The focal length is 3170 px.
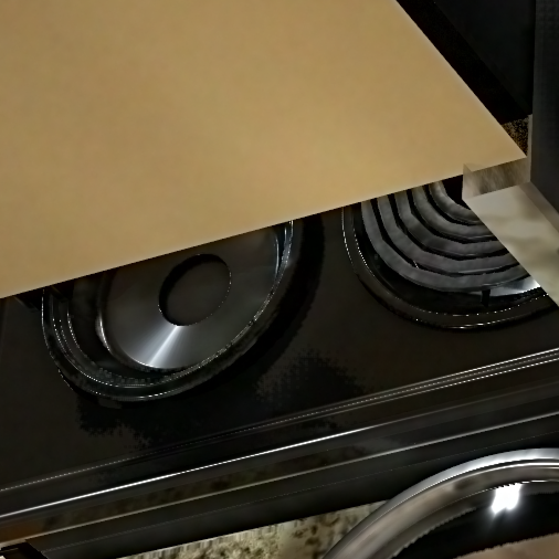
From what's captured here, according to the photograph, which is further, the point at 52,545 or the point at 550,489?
the point at 52,545

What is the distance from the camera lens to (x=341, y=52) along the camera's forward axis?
1.043 m

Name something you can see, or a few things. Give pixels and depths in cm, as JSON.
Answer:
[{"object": "burner", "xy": [383, 248], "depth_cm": 182.1}]

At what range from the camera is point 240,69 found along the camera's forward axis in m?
1.055

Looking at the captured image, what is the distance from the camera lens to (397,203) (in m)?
1.835

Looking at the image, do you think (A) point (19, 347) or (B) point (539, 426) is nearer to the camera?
(B) point (539, 426)

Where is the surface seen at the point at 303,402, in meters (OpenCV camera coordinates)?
(0.014, 0.071, 1.813)

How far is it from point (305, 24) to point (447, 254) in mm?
770

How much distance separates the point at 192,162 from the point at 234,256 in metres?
0.823

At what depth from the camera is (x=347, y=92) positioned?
1.061 m

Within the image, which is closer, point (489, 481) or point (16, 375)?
point (489, 481)

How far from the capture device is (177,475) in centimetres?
182.0

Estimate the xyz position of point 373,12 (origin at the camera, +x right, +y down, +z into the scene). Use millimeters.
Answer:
(31, -86, 1025)

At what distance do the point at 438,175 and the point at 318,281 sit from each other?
761 mm

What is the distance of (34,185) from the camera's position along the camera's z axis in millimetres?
1121

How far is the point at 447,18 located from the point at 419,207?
2.538ft

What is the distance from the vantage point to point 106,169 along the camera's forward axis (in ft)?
3.640

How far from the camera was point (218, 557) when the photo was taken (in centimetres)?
185.4
